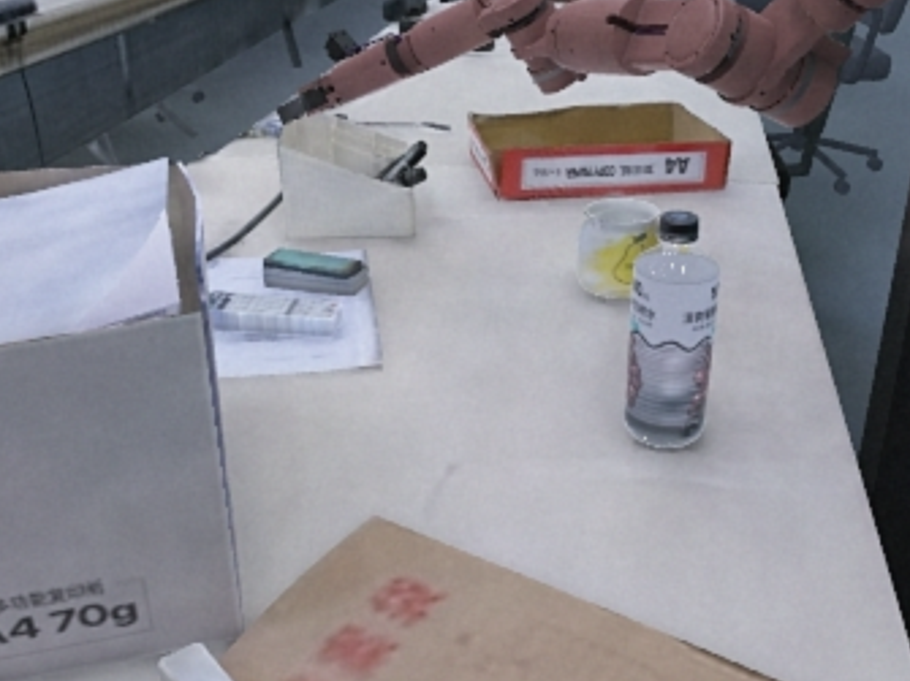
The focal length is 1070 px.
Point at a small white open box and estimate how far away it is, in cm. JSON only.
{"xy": [316, 196], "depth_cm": 129.9}
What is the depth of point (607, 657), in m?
0.66
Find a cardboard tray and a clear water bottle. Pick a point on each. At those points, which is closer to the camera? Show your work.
Cardboard tray: pixel (582, 139), depth ~ 166.7 cm
Clear water bottle: pixel (666, 278), depth ~ 82.0 cm
Compare the depths: 82.0 < 166.7
Closer to the camera: clear water bottle
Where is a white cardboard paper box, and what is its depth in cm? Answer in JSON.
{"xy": [33, 557], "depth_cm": 61.6}
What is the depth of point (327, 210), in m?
1.31
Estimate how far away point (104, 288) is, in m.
0.64
